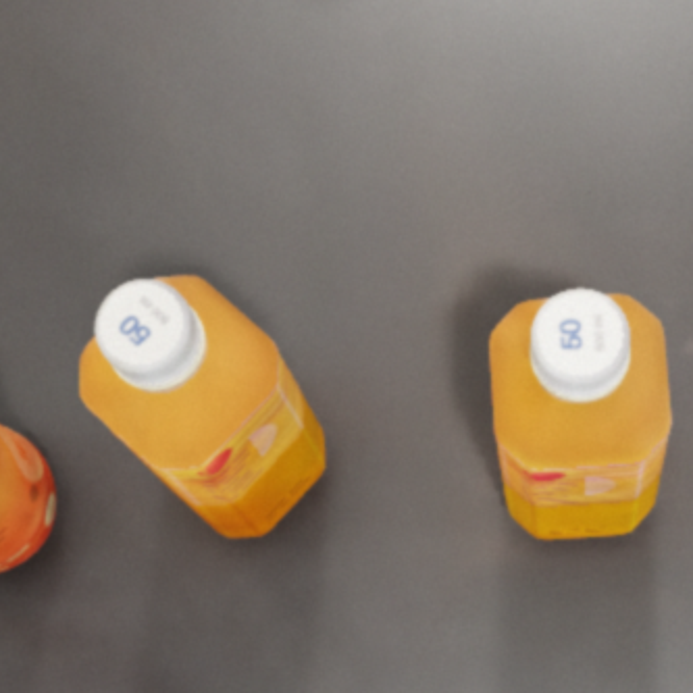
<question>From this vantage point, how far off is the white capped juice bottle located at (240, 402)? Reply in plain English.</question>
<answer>Somewhere near 666mm.</answer>
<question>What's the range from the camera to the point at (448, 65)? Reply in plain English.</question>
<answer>866mm from the camera.</answer>
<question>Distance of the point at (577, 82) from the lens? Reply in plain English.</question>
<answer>About 856mm from the camera.</answer>
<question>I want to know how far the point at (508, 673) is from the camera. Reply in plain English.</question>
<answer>I'd estimate 787mm.</answer>
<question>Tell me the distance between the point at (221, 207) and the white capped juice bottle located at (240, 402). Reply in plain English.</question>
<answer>Best guess: 211mm.</answer>
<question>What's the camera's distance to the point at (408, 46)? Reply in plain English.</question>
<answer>Around 870mm.</answer>
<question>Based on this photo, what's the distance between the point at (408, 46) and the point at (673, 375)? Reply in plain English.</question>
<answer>About 195mm.</answer>
